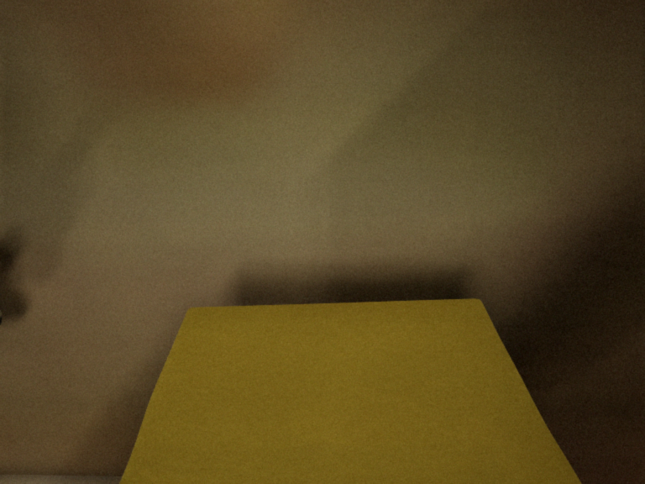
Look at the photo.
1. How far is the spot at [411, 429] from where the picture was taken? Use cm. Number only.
9.9
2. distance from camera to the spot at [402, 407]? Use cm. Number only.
10.5
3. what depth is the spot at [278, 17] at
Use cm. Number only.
15.1
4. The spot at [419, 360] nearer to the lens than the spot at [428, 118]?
yes
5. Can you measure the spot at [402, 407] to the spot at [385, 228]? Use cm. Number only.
6.9
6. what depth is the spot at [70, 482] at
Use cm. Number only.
19.1
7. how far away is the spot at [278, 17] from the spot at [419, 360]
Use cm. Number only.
8.0
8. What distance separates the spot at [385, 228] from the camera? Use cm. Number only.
16.8
